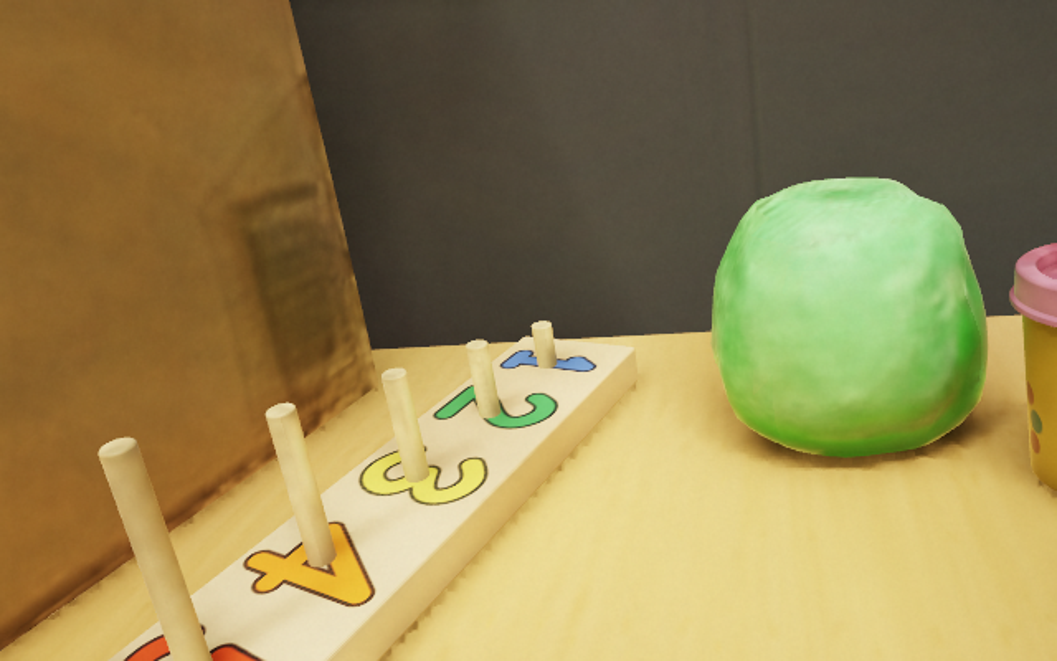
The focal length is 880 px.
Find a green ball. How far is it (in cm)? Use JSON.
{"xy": [853, 356], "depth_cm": 22.9}
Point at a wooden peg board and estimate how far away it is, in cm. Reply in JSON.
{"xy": [398, 509], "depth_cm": 23.7}
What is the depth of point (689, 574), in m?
0.215
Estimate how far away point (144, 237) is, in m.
0.257
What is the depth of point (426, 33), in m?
0.385
